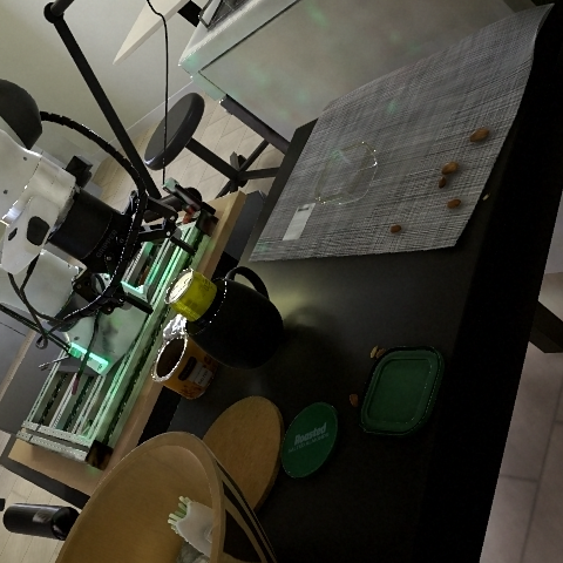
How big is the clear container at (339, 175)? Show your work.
Real span ≈ 9.1 cm
Edge pixels: (335, 205), (360, 142)
Span in the image = √((360 − 335)² + (205 − 142)²) = 68 px
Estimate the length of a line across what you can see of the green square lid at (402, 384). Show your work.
Real span ≈ 9.7 cm
Edge pixels: (385, 436), (415, 346)
Span in the image = √((415 − 385)² + (436 − 346)²) = 95 px
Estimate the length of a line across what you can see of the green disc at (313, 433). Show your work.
Real span ≈ 8.9 cm
Edge pixels: (292, 477), (329, 403)
Span in the image = √((329 − 292)² + (477 − 403)²) = 83 px
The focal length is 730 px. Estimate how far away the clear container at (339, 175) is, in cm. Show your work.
Depth = focal length × real span ÷ span in the image = 730 × 9.1 ÷ 68 = 97.7 cm
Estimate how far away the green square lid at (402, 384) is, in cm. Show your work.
Depth = focal length × real span ÷ span in the image = 730 × 9.7 ÷ 95 = 74.5 cm
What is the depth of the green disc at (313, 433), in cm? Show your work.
Depth = focal length × real span ÷ span in the image = 730 × 8.9 ÷ 83 = 78.3 cm
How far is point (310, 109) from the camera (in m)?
1.425
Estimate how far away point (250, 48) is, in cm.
133.2
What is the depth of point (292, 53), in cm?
129.7
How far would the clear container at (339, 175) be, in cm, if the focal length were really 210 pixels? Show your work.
Depth = focal length × real span ÷ span in the image = 210 × 9.1 ÷ 68 = 28.1 cm
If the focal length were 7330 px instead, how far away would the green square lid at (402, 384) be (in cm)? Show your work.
Depth = focal length × real span ÷ span in the image = 7330 × 9.7 ÷ 95 = 748.4 cm
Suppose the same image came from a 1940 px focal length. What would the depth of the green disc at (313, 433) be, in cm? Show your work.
Depth = focal length × real span ÷ span in the image = 1940 × 8.9 ÷ 83 = 208.0 cm
